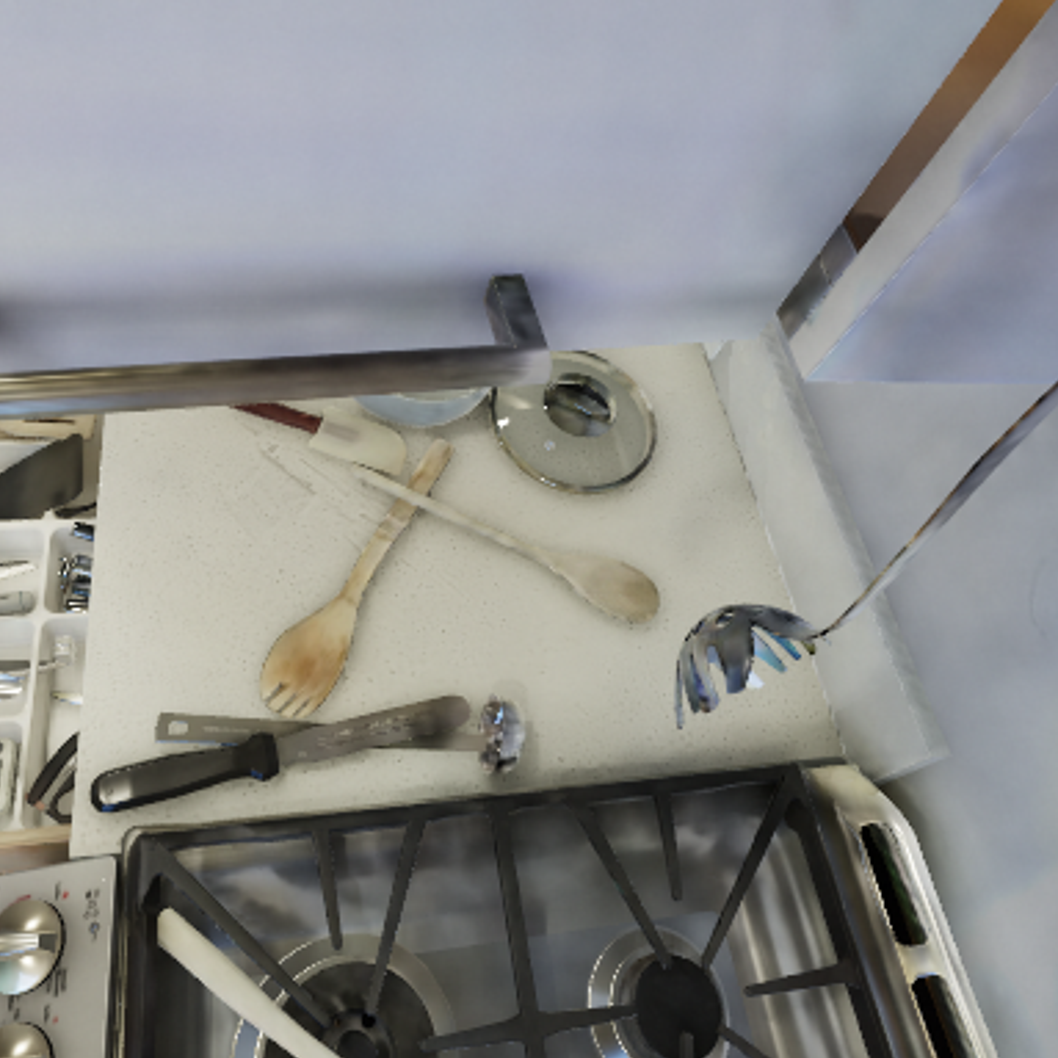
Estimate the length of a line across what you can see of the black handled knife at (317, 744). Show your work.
True size ~ 28.8 cm
Edge pixels: (88, 792), (469, 713)
Apparent size = sqrt((469 - 88)**2 + (792 - 713)**2) = 389 px
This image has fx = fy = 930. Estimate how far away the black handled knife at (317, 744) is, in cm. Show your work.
Distance from the camera = focal length * true size / apparent size = 930 * 28.8 / 389 = 68.9 cm
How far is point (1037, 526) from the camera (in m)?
0.643
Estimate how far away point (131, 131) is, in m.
0.224
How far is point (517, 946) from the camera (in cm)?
63.9
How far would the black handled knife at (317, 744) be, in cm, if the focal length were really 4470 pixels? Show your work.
Distance from the camera = focal length * true size / apparent size = 4470 * 28.8 / 389 = 330.9 cm
